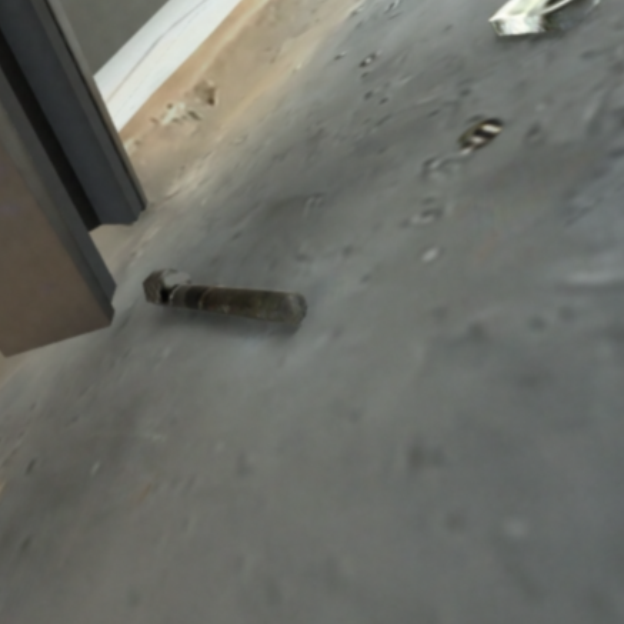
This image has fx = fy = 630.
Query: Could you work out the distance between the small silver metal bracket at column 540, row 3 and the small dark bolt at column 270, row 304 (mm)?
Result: That's roughly 77 millimetres.
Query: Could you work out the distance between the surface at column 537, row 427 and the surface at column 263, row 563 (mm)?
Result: That's roughly 35 millimetres.
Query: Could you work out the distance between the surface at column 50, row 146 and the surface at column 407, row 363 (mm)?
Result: That's roughly 92 millimetres.
